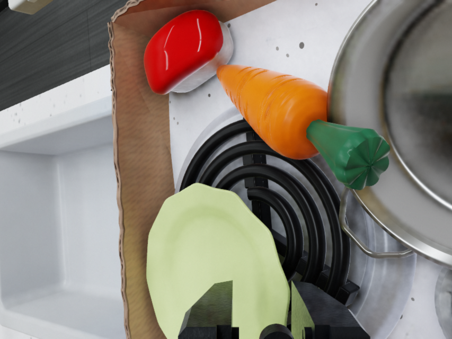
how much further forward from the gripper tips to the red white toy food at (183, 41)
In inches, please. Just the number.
2.2
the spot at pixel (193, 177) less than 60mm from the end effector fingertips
no
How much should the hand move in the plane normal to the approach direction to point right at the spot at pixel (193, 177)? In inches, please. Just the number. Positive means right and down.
[-1.3, -1.9]
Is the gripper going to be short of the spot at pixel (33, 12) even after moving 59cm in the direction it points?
no
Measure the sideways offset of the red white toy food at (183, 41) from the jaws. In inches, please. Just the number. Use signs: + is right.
-1.4
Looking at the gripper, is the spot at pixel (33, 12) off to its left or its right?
left
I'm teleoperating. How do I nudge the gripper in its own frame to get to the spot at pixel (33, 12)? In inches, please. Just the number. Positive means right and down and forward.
[-8.6, -8.2, 11.9]
